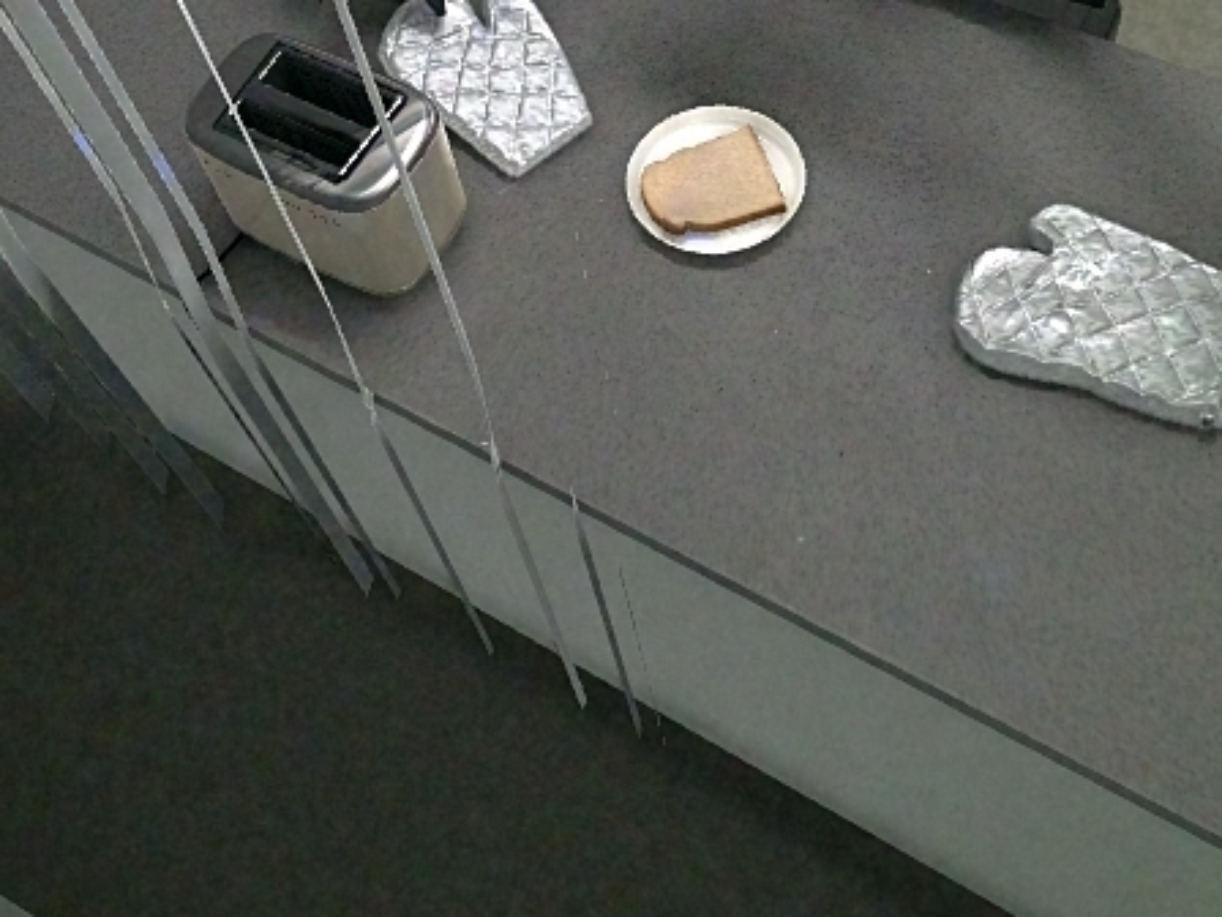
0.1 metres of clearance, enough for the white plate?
nope
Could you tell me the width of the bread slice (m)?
0.14 metres
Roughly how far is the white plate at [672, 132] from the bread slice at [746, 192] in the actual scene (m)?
0.12 metres
